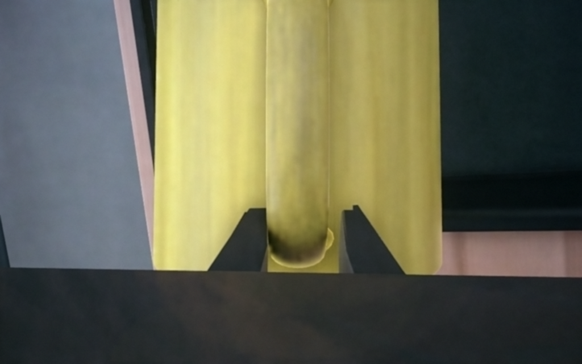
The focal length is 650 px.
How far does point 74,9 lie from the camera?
1.389 m

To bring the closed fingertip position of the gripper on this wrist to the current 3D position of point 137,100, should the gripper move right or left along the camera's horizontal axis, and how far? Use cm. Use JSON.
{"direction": "left", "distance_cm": 8.8}

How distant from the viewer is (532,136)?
11.35 inches

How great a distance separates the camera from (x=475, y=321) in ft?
0.073

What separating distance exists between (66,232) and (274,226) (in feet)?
4.905

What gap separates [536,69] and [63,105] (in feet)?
4.345

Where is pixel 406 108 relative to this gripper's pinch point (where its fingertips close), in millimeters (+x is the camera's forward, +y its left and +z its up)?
(25, -28, 29)

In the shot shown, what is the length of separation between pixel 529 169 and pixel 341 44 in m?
0.168

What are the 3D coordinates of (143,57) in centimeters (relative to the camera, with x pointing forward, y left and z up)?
(33.8, 7.6, 6.4)

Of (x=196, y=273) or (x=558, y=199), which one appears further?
(x=558, y=199)

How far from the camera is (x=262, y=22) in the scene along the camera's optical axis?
0.155m

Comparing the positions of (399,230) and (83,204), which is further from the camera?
(83,204)

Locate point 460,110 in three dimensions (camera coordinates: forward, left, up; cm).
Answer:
(29.8, -7.7, 3.2)

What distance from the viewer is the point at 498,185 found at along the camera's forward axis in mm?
293

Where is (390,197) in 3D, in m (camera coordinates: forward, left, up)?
(0.164, -0.025, -0.004)

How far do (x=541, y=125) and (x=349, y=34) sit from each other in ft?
0.531

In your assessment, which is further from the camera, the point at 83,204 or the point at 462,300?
the point at 83,204

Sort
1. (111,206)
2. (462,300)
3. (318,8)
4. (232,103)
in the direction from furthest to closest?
(111,206) → (232,103) → (318,8) → (462,300)

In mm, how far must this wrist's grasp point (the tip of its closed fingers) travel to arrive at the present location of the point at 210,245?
33

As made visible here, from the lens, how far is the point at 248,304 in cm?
2.3

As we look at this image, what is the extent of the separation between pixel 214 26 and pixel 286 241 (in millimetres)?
62

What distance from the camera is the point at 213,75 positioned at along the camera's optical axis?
160 millimetres

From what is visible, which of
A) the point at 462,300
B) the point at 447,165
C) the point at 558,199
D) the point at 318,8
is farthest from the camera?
the point at 447,165

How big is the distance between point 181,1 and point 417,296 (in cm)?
15.4

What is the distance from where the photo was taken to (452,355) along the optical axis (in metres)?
0.020

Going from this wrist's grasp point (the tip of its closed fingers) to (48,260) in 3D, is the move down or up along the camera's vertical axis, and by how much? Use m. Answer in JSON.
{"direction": "down", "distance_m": 0.176}

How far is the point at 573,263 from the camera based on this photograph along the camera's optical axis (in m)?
0.296
